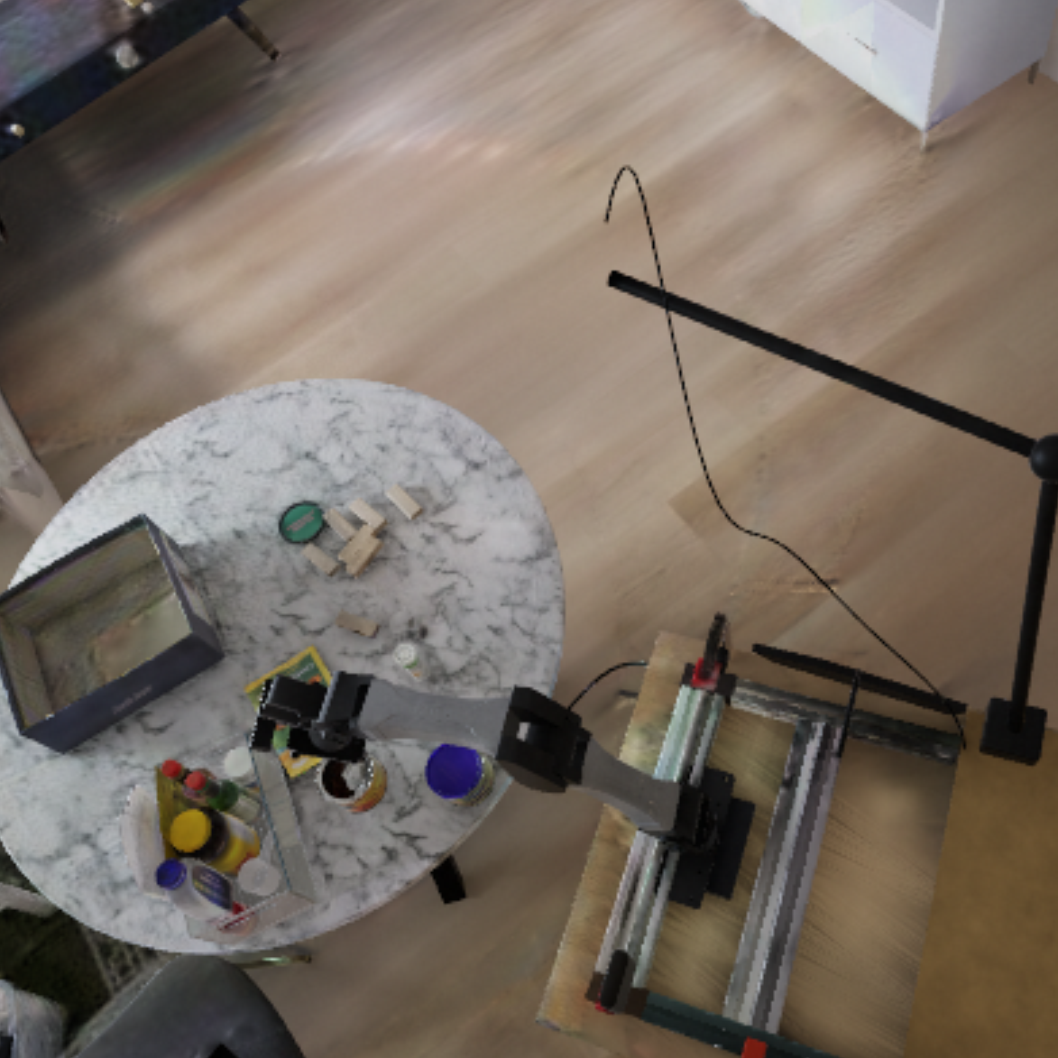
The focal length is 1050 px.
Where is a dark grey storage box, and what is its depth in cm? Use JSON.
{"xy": [55, 637], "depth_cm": 184.6}
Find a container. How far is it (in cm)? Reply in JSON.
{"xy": [234, 834], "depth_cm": 151.9}
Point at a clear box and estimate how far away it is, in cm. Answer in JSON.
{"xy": [288, 853], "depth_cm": 151.4}
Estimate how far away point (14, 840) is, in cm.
168.3
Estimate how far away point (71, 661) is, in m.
1.818
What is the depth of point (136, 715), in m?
1.754
